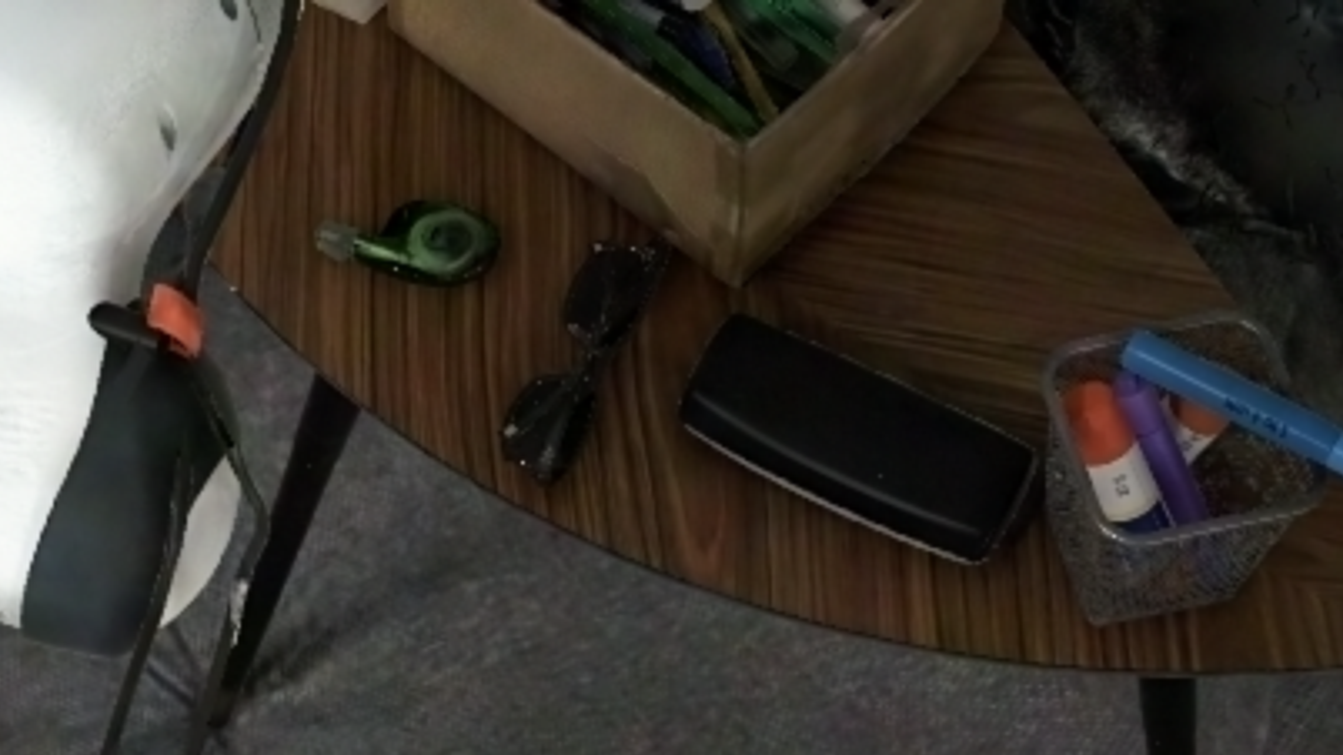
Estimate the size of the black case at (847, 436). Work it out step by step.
Physical span ≈ 15.5 cm
Opposite edges: (695, 366), (1015, 514)
Span in pixels = √((1015 − 695)² + (514 − 366)²) = 353 px
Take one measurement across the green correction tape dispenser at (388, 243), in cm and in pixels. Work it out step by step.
Physical span ≈ 8.6 cm
Opposite edges: (318, 243), (500, 243)
Span in pixels = 500 − 318 = 182 px
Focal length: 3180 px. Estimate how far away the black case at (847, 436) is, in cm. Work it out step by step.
Distance = focal length × physical span ÷ span in pixels = 3180 × 15.5 ÷ 353 = 139.6 cm
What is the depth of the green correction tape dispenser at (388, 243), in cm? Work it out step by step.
Distance = focal length × physical span ÷ span in pixels = 3180 × 8.6 ÷ 182 = 150.3 cm
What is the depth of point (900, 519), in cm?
139.1
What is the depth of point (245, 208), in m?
1.521
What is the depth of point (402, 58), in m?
1.555
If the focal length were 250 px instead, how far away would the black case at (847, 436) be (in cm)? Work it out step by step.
Distance = focal length × physical span ÷ span in pixels = 250 × 15.5 ÷ 353 = 11.0 cm
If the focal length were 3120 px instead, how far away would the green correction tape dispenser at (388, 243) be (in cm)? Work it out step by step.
Distance = focal length × physical span ÷ span in pixels = 3120 × 8.6 ÷ 182 = 147.4 cm
